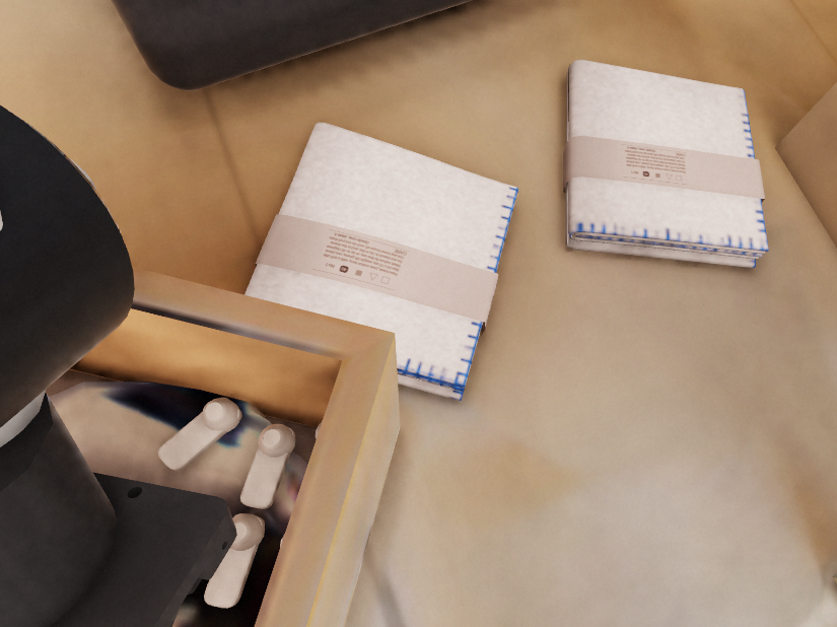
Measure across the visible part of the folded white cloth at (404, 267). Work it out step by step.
Real size ≈ 17.0 cm
Endpoints: (272, 222), (493, 297)
Size in pixels = √((493 - 272)² + (297 - 222)²) = 233 px
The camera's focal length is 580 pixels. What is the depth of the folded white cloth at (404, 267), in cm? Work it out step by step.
Depth = focal length × real size / size in pixels = 580 × 17.0 / 233 = 42.3 cm
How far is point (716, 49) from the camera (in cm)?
59.1
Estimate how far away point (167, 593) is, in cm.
15.4
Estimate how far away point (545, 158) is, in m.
0.510
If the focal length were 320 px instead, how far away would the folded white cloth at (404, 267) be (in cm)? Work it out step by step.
Depth = focal length × real size / size in pixels = 320 × 17.0 / 233 = 23.3 cm
